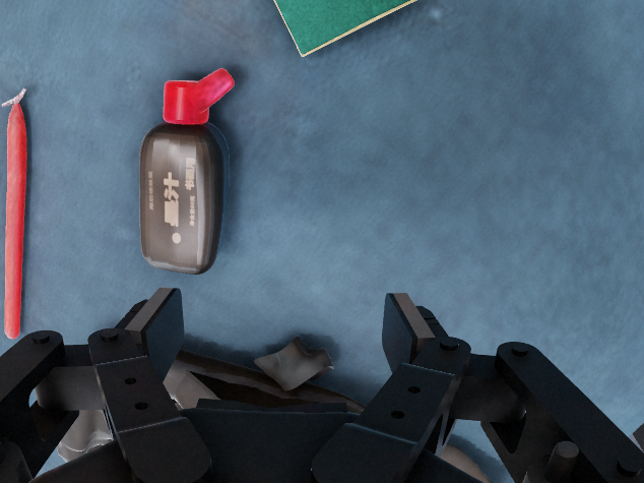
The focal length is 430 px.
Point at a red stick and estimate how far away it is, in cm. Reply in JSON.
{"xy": [14, 280], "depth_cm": 26.2}
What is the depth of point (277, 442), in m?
0.068
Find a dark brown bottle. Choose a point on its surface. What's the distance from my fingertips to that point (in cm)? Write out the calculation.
Where the fingertips would meet: at (282, 315), depth ≈ 14.8 cm
Dark brown bottle: at (183, 230), depth ≈ 22.2 cm
Forward = object depth − fingertip depth = 22.2 − 14.8 = 7.4 cm
Right of the fingertips ≈ -5.9 cm
Down from the fingertips ≈ -2.3 cm
Straight-line distance = √(forward² + right² + down²) = √(7.4² + (-5.9)² + (-2.3)²) = 9.7 cm
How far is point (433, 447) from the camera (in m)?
0.081
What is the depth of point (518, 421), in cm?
9.5
